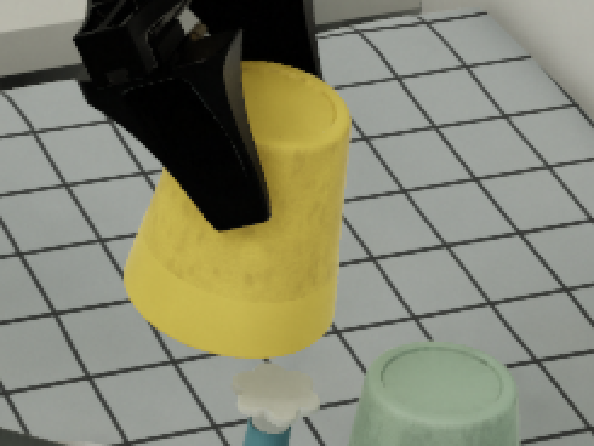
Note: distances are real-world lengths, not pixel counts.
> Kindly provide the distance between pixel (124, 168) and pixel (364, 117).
0.4 feet
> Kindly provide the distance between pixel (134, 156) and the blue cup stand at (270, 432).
1.3 feet
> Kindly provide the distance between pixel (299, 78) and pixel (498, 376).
0.4 feet
